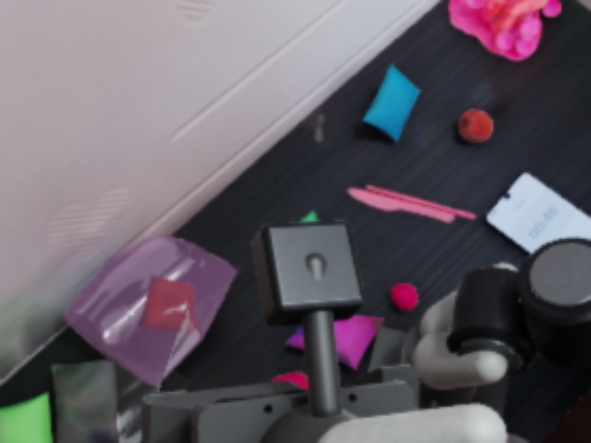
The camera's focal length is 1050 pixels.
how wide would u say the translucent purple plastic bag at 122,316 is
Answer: 4.2 inches
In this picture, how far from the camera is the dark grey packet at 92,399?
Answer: 35.5 inches
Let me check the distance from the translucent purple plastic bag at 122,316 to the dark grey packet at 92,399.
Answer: 3.0 inches
